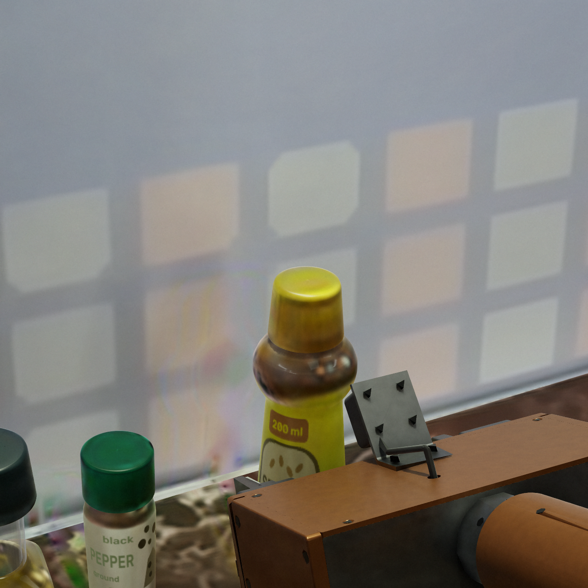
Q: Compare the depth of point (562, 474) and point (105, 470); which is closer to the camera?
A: Point (562, 474)
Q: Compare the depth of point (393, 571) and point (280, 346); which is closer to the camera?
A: Point (393, 571)
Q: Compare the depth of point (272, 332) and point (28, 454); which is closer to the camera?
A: Point (28, 454)
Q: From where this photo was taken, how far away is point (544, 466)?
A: 61.9 centimeters
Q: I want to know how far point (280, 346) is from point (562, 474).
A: 16.4 centimeters
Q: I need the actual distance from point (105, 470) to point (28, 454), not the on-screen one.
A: 17.9 centimeters
